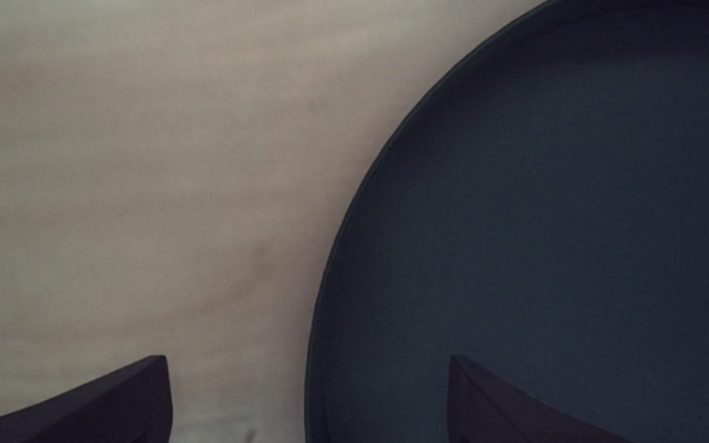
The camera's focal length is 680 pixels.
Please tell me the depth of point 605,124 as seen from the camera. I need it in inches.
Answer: 5.6in.
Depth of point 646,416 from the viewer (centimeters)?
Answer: 14.4cm.
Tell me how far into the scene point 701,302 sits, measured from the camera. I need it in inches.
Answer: 5.6in.
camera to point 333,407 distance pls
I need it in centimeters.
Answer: 14.5cm.
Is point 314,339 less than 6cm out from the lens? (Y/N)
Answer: N.
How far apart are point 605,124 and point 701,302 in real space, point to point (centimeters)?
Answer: 4.3cm.
